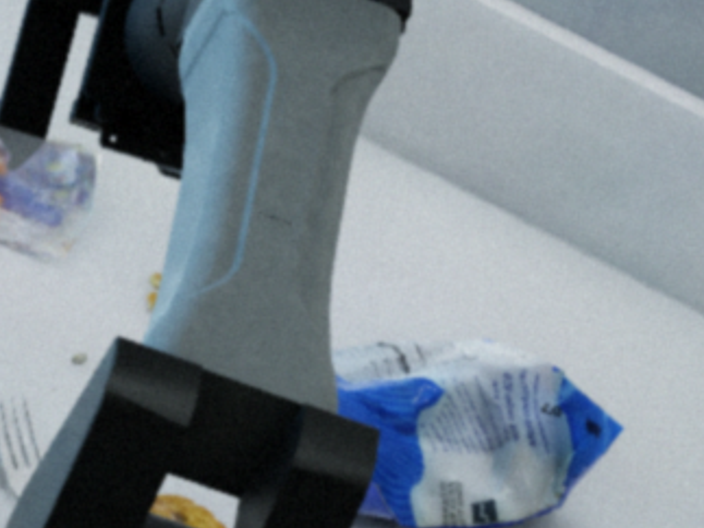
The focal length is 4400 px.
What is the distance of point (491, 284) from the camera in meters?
2.263

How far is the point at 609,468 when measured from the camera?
2.170 meters

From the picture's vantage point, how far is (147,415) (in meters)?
1.360

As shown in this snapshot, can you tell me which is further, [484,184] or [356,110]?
[484,184]

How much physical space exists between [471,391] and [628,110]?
0.267 m

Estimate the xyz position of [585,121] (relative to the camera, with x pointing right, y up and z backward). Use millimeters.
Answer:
(122, 74, -2294)

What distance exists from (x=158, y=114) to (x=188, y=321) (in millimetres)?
302

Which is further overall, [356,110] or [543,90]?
[543,90]

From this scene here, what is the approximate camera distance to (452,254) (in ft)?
7.452

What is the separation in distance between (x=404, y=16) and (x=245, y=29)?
0.204ft

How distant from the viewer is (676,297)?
232.8 centimetres

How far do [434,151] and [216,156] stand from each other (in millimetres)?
888

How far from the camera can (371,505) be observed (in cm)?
203.3

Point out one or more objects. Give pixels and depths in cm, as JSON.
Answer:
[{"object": "white plastic fork", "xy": [16, 478], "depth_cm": 195.4}]

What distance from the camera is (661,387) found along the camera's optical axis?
7.386ft

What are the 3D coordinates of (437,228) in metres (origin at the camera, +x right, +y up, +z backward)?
(0.044, 0.019, -2.286)

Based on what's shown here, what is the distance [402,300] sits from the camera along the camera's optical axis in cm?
221.6
